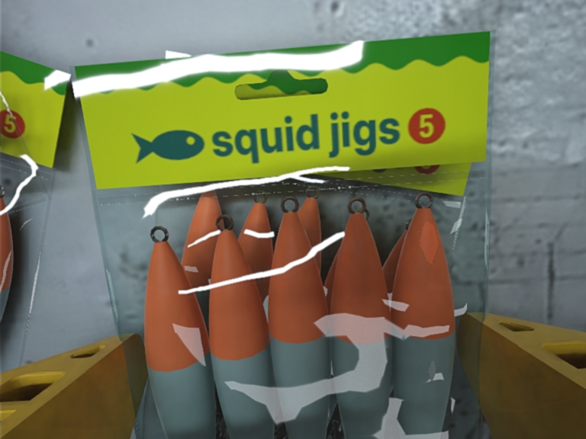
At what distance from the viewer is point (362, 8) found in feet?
0.336

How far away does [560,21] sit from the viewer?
10.4 cm

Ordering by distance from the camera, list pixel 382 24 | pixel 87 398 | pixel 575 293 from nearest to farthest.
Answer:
pixel 87 398
pixel 382 24
pixel 575 293

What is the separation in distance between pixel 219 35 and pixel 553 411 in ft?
0.408

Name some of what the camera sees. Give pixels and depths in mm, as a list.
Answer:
- bagged jig pack [217,235]: 80 mm

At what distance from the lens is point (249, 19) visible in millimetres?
103

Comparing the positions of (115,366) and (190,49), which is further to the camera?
(190,49)

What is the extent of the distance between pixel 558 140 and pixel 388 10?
7.2cm

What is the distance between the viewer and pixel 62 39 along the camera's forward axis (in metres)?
0.103

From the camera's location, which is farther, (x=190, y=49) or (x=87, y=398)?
(x=190, y=49)

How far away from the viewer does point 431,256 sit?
79mm

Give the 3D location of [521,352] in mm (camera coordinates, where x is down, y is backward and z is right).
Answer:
(27, -68, 47)

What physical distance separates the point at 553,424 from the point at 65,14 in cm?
16.0

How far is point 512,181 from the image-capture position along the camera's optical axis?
11.4 centimetres

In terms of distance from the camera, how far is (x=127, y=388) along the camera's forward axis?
0.280ft

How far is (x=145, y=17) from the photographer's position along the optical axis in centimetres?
10.2

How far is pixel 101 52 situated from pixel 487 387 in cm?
14.5

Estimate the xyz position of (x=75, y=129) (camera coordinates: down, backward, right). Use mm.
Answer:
(-30, -109, -72)
